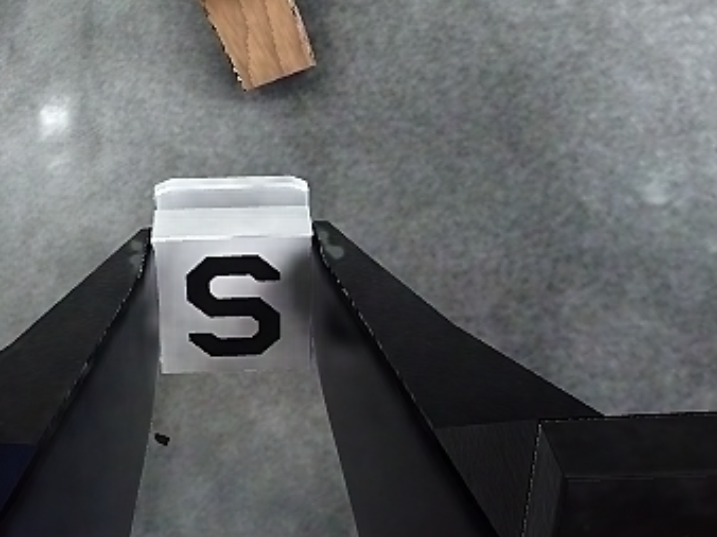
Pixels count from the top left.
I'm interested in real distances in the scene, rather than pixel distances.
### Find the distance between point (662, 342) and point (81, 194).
Somewhere around 12.0 cm.

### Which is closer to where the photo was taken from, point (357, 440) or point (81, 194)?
Point (357, 440) is in front.

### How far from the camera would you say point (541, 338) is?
I'd estimate 17.7 cm.

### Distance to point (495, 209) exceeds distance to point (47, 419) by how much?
10.2 cm.

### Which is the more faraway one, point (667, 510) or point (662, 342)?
Point (662, 342) sits farther back.

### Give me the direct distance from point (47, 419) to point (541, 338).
My estimate is 11.3 cm.

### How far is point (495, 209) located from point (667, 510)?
Approximately 12.8 cm.

